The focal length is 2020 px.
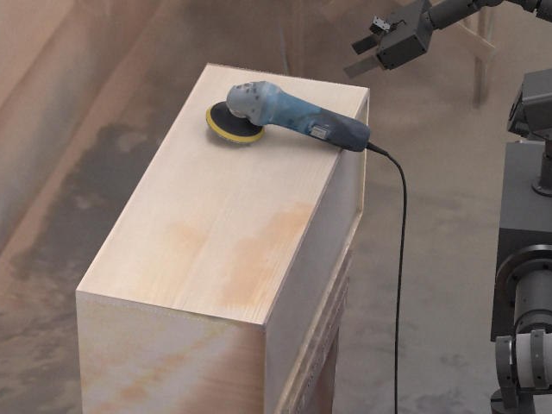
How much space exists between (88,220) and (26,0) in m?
0.642

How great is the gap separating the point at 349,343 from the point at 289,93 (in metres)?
1.282

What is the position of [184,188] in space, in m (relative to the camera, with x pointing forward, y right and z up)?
(3.851, -0.175, 0.035)

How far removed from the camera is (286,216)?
12.416 feet

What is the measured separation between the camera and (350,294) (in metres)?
5.433

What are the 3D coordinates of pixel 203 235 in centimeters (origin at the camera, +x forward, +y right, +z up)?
(373.0, -13.4, -5.3)

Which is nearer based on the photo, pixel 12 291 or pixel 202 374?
pixel 202 374

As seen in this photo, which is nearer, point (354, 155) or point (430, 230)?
point (354, 155)

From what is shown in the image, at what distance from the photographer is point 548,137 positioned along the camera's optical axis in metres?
3.500

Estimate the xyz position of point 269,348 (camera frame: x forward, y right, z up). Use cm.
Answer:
(365.6, -1.2, -25.6)

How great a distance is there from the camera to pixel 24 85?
18.079 ft

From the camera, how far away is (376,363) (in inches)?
204.20

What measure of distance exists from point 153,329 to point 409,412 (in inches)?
61.29

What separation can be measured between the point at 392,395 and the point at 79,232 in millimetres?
1106

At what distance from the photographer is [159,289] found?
3.600 metres

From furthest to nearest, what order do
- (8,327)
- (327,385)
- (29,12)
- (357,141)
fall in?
(29,12) > (8,327) > (327,385) > (357,141)

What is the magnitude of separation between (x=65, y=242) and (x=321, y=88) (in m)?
1.669

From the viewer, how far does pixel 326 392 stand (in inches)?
171.43

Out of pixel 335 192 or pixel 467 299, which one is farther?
pixel 467 299

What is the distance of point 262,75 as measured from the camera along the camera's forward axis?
13.721 feet

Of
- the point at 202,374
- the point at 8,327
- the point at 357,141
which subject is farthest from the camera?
the point at 8,327

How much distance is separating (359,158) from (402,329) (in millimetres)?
1162

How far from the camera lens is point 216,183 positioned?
12.685 feet
